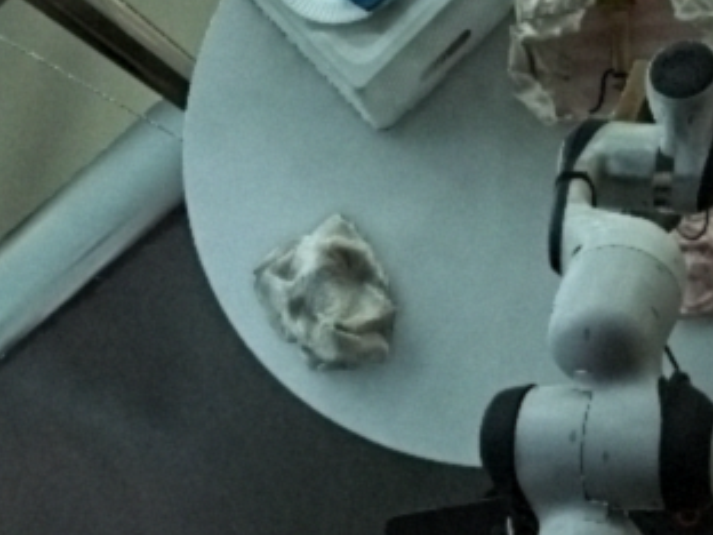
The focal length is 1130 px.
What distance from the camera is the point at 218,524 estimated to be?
2478 mm

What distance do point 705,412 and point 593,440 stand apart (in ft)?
0.31

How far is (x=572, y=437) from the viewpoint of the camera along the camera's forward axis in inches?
38.89

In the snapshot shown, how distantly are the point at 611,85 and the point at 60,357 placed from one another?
1509mm

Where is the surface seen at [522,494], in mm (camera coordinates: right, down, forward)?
(149, 207, 1022)

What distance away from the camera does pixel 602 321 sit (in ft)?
3.25

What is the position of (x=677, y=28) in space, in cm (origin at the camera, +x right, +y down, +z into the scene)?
(44.8, -33.3, 164.9)

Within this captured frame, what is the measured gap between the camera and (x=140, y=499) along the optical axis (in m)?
2.53

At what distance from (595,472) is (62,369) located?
186.9 cm

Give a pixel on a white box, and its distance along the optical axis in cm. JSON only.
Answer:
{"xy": [398, 65], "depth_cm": 158.8}

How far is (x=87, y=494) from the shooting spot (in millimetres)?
2558

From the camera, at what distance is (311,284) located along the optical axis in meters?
1.66

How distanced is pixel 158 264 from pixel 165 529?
1.999 ft

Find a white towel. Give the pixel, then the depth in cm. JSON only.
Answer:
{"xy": [330, 314], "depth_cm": 164.4}

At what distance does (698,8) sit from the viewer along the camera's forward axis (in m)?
1.52

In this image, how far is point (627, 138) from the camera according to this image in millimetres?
1268
